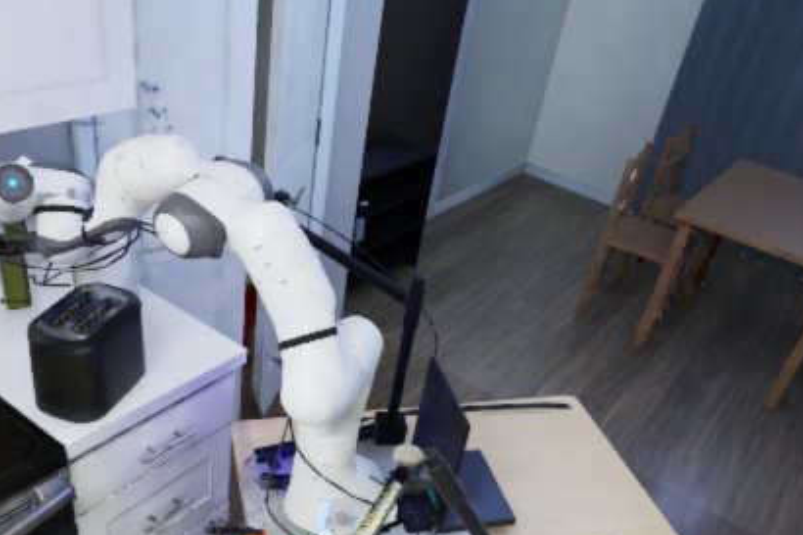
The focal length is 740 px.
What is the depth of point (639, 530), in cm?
160.2
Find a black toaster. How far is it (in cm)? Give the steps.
Pixel: (93, 357)
Endpoints: (80, 284), (93, 421)
Size in the image = sqrt((93 - 80)^2 + (421 - 284)^2) = 138 px
Real size ≈ 28.4 cm
Distance from the camera = focal length * real size / size in the image = 740 * 28.4 / 138 = 152.3 cm
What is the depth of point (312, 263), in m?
1.166
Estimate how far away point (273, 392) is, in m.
2.987
